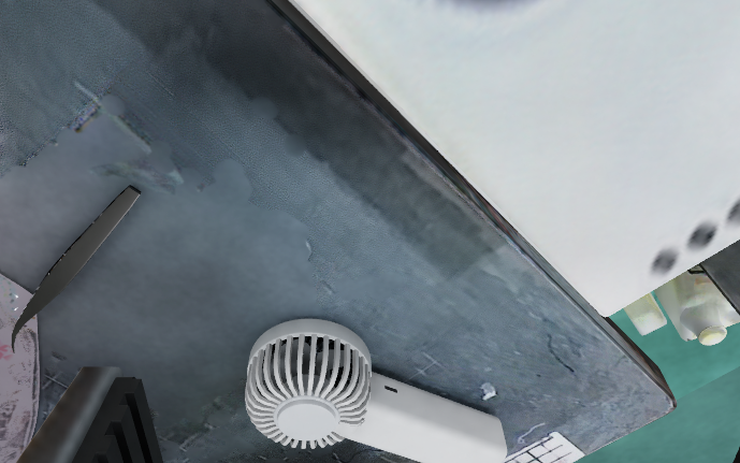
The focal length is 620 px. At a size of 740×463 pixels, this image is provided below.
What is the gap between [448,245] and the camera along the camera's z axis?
27.9 cm

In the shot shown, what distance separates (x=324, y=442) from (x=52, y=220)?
16.1 centimetres

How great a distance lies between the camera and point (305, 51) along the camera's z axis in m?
0.228

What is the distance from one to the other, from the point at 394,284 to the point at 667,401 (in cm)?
17.5

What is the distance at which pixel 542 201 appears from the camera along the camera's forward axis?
0.128 m

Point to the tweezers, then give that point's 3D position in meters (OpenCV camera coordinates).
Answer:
(85, 242), at (-0.121, 0.005, 0.269)

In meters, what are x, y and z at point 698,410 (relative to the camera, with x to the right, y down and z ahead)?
(0.870, 0.475, 1.639)

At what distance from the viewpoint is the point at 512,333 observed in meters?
0.311

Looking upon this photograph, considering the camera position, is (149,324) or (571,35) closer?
(571,35)

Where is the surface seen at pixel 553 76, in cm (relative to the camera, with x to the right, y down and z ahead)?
(3.3, -2.8, 11.3)

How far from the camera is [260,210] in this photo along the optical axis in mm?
267

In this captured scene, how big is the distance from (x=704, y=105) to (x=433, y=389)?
0.245 metres

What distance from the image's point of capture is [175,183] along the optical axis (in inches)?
10.21

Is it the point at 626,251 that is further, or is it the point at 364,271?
the point at 364,271

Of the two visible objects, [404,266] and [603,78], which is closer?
[603,78]

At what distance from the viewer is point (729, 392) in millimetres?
1599

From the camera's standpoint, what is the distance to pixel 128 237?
27.5 centimetres

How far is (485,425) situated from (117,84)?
24.1 cm

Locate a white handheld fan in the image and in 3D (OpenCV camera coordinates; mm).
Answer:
(285,387), at (-38, 70, 281)
